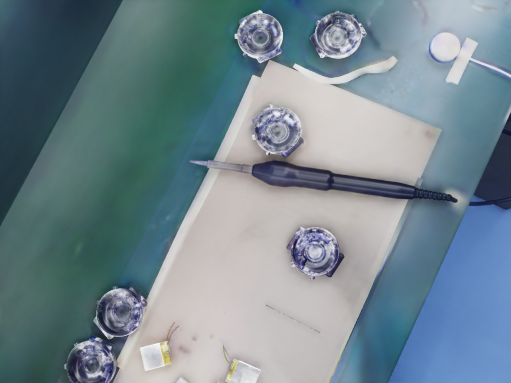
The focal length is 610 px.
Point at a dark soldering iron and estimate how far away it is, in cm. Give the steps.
Position in the image: (274, 177)
Edges: (189, 161), (451, 198)
Apparent size = sqrt((451 - 189)^2 + (198 - 161)^2) = 265 px
Physical size ≈ 24.4 cm
Distance = focal length * physical size / apparent size = 610 * 24.4 / 265 = 56.2 cm
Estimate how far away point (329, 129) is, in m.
0.589
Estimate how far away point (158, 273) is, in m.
0.581
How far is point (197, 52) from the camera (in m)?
0.613
